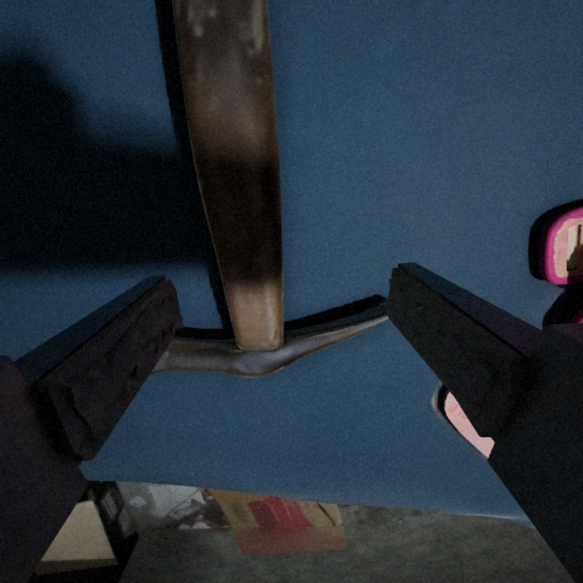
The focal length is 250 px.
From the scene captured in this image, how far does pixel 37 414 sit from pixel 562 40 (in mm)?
201

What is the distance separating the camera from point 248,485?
22.1 centimetres

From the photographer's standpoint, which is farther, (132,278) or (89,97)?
(132,278)

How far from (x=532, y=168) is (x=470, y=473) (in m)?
0.213

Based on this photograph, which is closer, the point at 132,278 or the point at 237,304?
the point at 237,304

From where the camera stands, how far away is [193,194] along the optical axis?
0.128 m

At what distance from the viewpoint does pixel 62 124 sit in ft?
0.381

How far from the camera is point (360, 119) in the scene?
116 mm

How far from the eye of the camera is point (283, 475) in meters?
0.203

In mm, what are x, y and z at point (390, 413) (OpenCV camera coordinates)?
(69, 85, 175)

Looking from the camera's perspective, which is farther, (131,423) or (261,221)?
(131,423)

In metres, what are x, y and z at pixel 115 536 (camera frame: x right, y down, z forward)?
(-0.627, 0.869, 0.894)

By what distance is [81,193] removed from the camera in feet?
0.418

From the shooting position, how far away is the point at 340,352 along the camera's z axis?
0.525 feet

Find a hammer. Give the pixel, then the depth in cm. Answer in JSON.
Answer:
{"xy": [230, 127], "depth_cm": 9.2}

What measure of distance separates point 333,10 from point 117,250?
0.150m

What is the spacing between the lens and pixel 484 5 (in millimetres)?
100

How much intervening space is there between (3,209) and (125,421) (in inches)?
6.00
